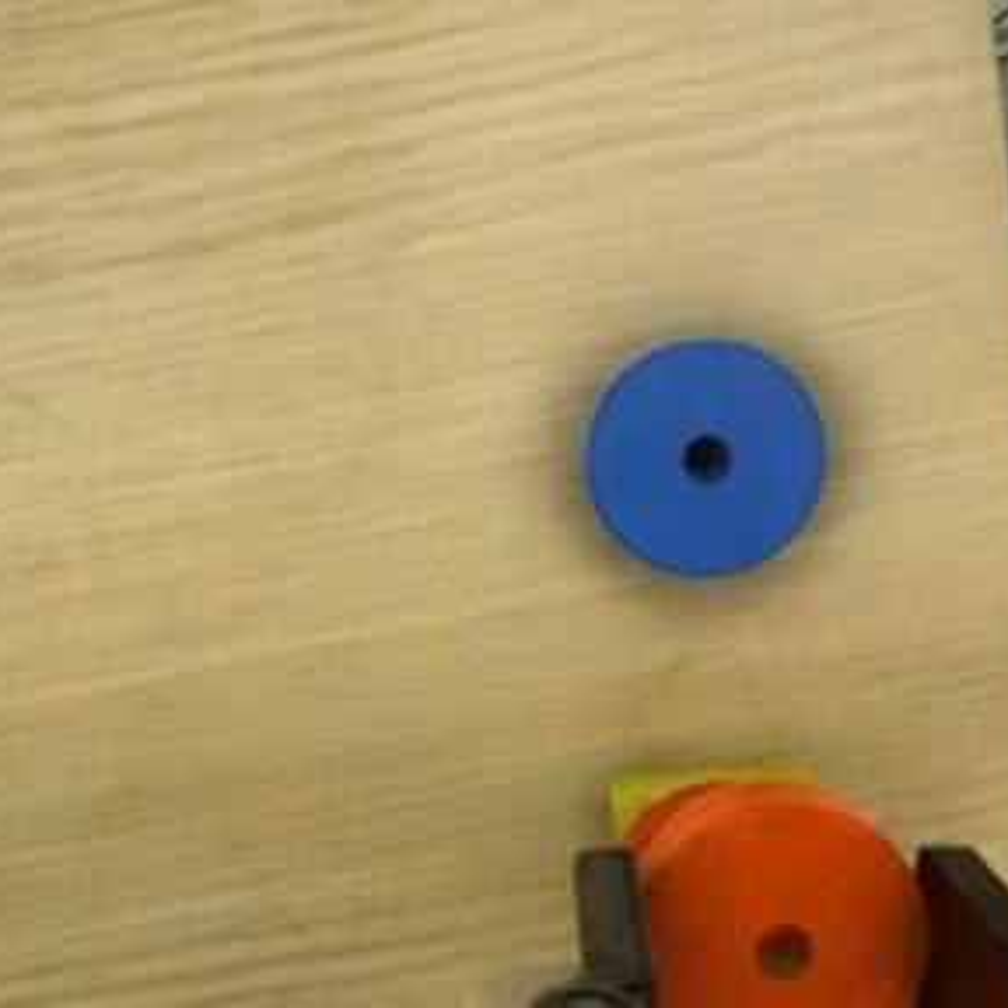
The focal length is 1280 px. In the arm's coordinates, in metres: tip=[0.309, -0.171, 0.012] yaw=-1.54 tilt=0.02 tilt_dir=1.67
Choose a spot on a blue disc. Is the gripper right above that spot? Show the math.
Blue disc: pixel (652, 523)
Going straight down, the gripper lands at: (734, 823)
Gap right in the image ≈ -0.012 m
Gap up in the image ≈ 0.043 m
Image right, in the arm's axes = (cos(yaw), sin(yaw)) = (cos(-1.54), sin(-1.54)) = (0.031, -1.000)
Image up, in the arm's axes = (-sin(yaw), cos(yaw)) = (1.000, 0.031)
Move = gap right × image right + gap up × image up = -0.012 × (0.031, -1.000) + 0.043 × (1.000, 0.031) = (0.043, 0.013) m
Goal = tip + move = (0.309, -0.171) + (0.043, 0.013) = (0.352, -0.158) m
Distance to move = √(0.043² + 0.013²) = 0.045 m
Lined up (within 0.02 m)? 0.045 ≥ 0.02, so no
